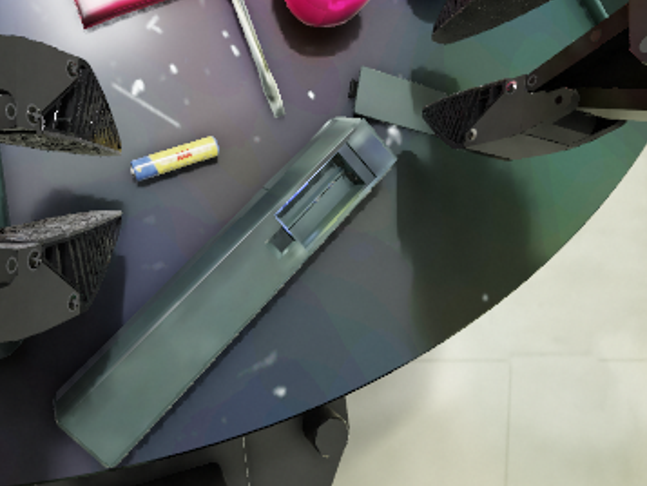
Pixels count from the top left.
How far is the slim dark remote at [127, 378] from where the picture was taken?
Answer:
21.9 centimeters
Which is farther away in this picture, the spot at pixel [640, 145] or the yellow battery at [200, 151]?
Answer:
the spot at pixel [640, 145]
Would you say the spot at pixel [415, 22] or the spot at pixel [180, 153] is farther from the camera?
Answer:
the spot at pixel [415, 22]
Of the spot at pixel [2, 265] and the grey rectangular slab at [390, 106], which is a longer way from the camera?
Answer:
the grey rectangular slab at [390, 106]
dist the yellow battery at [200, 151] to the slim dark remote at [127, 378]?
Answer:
10.9 centimeters
